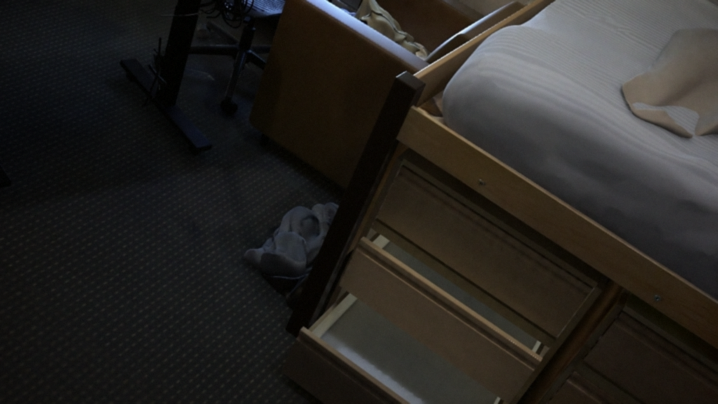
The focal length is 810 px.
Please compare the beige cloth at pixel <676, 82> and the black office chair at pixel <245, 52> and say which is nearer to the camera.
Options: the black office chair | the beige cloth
the beige cloth
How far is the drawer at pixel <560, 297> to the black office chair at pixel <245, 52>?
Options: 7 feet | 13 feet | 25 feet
7 feet
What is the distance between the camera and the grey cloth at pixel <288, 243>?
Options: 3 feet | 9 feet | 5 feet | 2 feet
9 feet
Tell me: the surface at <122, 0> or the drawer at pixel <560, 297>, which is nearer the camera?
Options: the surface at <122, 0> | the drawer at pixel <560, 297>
the drawer at pixel <560, 297>
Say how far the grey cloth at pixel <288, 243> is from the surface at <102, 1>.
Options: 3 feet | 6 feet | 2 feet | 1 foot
6 feet
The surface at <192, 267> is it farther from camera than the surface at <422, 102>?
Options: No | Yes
Yes
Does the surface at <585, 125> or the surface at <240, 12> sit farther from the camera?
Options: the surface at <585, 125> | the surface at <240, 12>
the surface at <240, 12>
